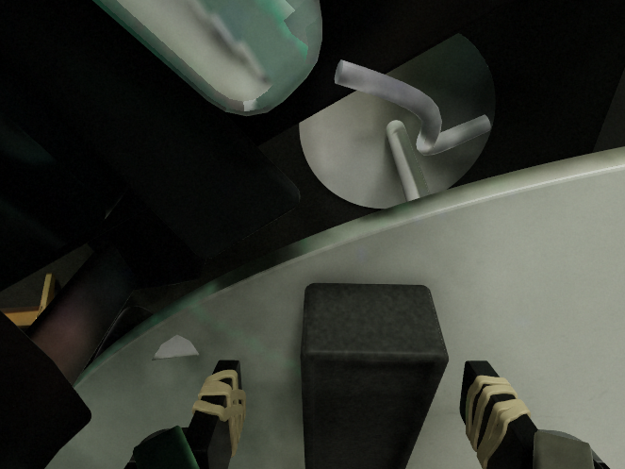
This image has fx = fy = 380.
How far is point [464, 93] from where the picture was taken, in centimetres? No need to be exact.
~114 cm.
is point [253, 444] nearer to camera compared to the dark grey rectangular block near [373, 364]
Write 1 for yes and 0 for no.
0
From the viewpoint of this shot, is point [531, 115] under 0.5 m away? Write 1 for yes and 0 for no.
0
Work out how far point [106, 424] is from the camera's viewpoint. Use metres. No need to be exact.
~0.23 m.
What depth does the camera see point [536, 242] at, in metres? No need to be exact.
~0.13 m.
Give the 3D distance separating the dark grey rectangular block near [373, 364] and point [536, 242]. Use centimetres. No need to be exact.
~7 cm.
